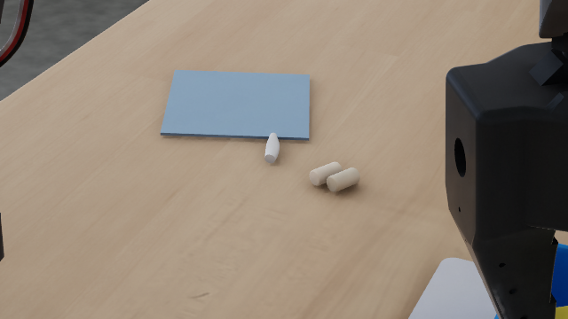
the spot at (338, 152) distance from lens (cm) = 61.9
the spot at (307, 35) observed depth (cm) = 74.9
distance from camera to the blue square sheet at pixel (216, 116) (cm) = 64.5
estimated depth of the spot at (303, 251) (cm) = 54.0
